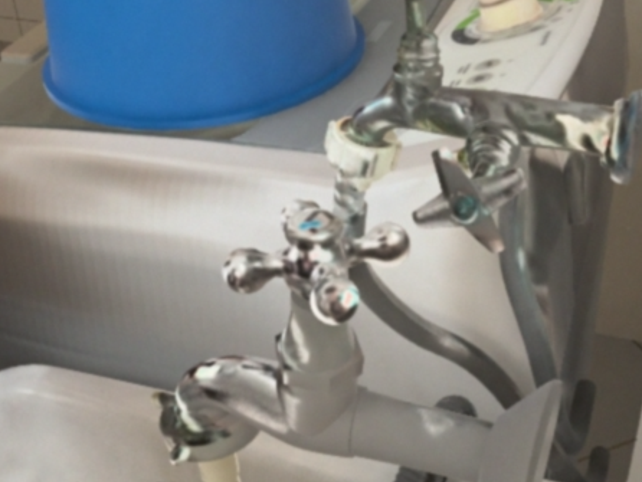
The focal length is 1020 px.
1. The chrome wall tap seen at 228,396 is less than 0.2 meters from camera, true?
no
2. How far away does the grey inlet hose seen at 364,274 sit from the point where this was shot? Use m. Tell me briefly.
Approximately 0.566 meters.
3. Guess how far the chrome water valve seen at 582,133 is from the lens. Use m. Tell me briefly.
Approximately 0.446 meters.
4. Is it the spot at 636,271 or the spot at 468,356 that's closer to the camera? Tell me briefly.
Should be the spot at 468,356.
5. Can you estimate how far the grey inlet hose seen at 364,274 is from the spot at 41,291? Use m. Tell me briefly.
Estimated: 0.384 meters.
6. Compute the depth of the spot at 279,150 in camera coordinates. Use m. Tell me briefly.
It's 0.772 meters away.
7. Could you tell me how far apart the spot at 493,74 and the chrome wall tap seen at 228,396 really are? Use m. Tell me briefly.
Just about 0.538 meters.
